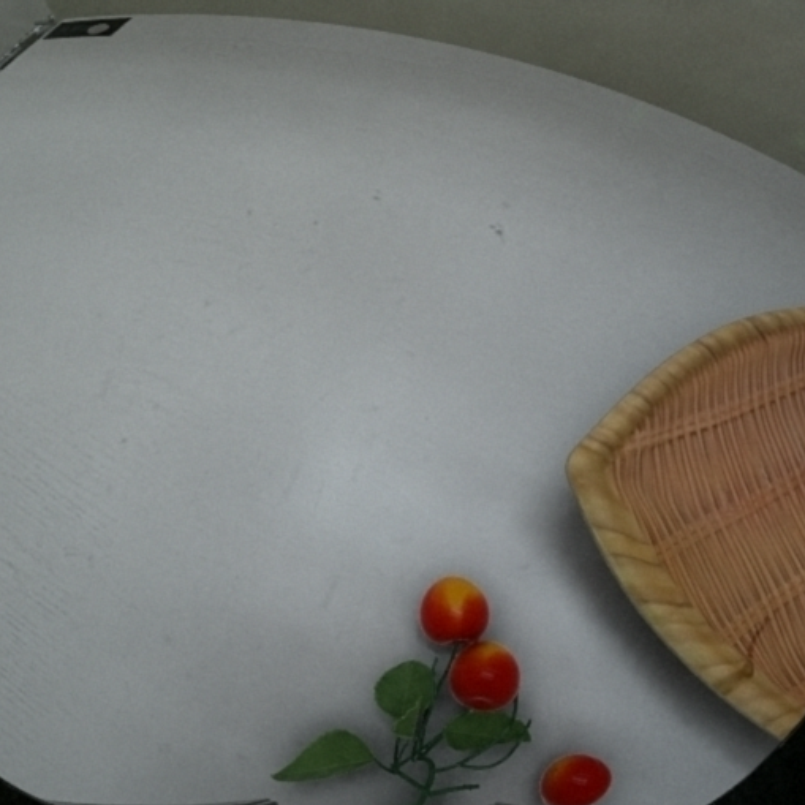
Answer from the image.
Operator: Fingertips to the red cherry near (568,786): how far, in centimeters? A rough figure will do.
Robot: 9 centimeters
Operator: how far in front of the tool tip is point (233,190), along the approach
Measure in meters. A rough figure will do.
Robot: 0.22 meters
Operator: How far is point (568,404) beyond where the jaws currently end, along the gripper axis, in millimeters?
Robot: 147 millimeters
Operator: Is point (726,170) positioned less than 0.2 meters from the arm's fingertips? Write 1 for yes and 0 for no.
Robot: 0
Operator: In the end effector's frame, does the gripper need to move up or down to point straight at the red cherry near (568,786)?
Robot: Down
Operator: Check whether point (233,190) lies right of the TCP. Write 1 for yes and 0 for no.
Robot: 0
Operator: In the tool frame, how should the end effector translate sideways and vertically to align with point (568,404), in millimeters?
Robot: Right 71 millimeters; up 57 millimeters
